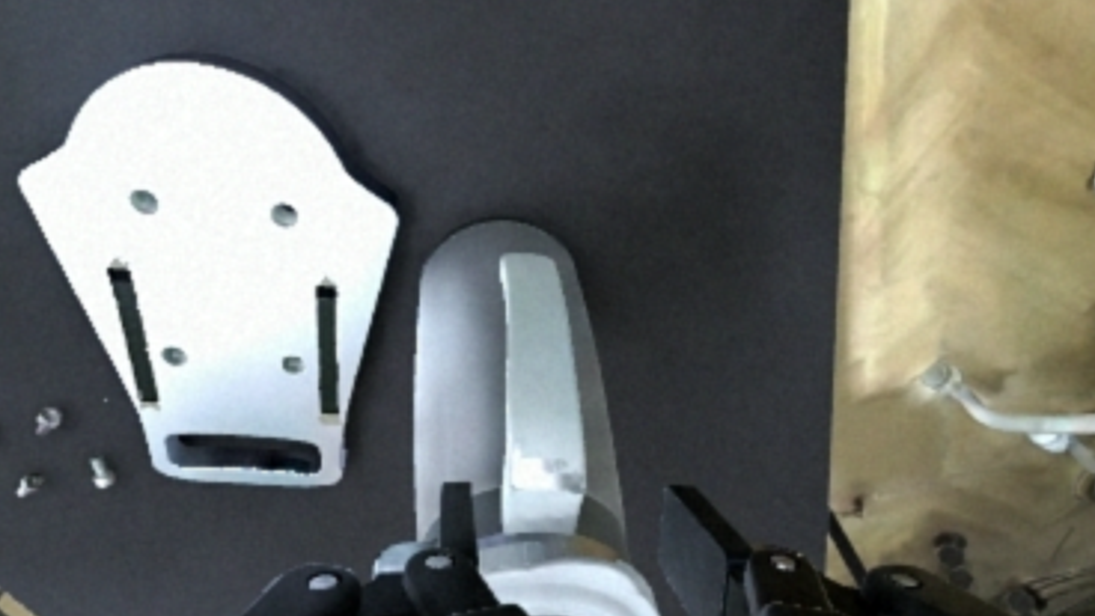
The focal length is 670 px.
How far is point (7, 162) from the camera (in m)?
0.353
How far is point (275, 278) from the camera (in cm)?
37.6
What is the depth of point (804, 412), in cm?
48.2
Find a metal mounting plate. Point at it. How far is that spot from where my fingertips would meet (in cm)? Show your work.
Where the fingertips would meet: pixel (562, 517), depth ≈ 16.7 cm
Metal mounting plate: pixel (182, 284), depth ≈ 37.6 cm
Ahead = object depth - fingertip depth = 37.6 - 16.7 = 20.9 cm
Right of the fingertips ≈ -18.9 cm
Down from the fingertips ≈ -8.1 cm
Total distance = √(ahead² + right² + down²) = √(20.9² + (-18.9)² + (-8.1)²) = 29.3 cm
